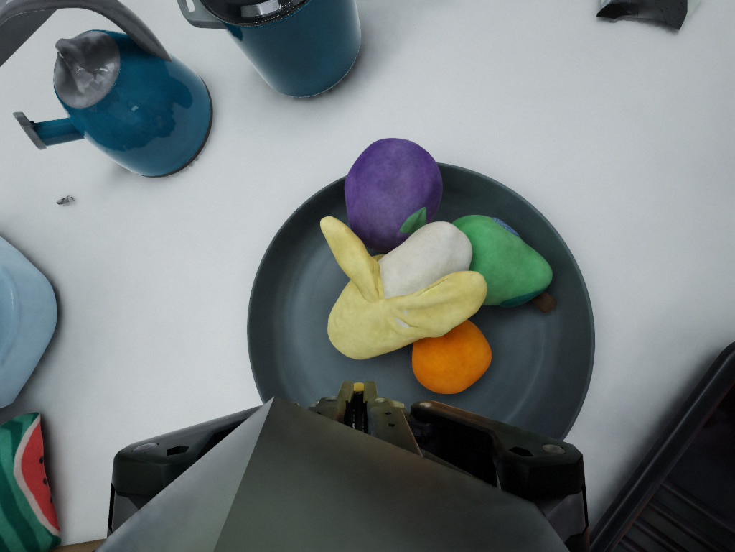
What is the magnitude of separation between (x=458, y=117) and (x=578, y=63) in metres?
0.102

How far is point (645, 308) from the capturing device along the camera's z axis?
0.719 feet

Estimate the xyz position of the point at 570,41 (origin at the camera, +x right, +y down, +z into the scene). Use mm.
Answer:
(169, -194, 244)

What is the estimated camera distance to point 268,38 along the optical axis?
0.214m

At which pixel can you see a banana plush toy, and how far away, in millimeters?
(424,304), 159 millimeters

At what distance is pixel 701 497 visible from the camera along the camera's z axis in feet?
0.664

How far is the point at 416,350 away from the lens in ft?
0.675

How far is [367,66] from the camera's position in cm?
27.6

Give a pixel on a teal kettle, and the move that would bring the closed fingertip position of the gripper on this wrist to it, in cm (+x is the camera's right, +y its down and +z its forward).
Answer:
[174,116], offset (-17.1, -21.6, 10.0)

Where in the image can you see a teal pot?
[279,53]

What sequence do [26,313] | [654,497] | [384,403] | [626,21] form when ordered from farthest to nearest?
[26,313] → [626,21] → [654,497] → [384,403]

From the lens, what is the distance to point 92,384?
1.003ft

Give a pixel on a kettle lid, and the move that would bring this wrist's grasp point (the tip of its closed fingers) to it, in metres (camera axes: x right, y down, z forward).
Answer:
[87,57], offset (-0.217, -0.244, 0.065)

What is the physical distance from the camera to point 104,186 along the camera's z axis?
32.3 cm

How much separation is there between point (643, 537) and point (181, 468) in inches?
12.06

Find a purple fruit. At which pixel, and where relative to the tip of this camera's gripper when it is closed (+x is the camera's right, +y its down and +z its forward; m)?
(401,200), offset (0.025, -0.115, 0.007)

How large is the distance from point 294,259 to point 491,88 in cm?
22.6

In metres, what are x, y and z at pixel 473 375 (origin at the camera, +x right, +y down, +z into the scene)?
(0.070, 0.065, 0.194)

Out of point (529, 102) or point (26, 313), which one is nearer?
point (529, 102)

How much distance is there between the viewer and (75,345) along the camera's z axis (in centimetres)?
31.4

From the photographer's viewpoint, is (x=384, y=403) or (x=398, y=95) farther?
(x=398, y=95)

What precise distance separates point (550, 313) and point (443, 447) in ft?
0.501
